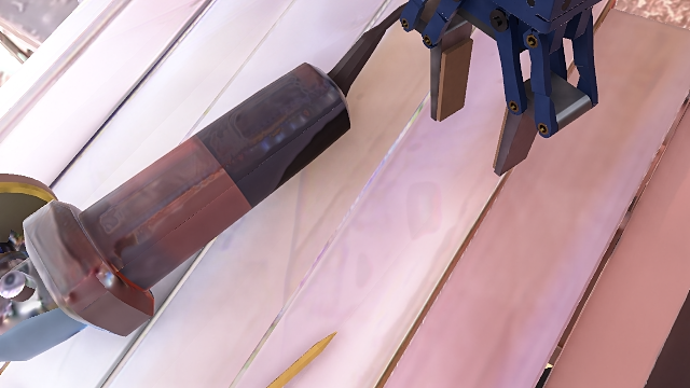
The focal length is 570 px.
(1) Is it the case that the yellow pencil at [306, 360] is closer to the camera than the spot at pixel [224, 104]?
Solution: Yes
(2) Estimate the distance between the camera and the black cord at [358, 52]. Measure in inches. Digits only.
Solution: 14.7
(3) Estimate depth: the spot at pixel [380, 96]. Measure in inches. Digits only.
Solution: 16.0
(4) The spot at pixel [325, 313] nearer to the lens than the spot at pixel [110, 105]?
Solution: Yes
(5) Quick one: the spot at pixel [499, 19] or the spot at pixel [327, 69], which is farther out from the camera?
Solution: spot at pixel [327, 69]
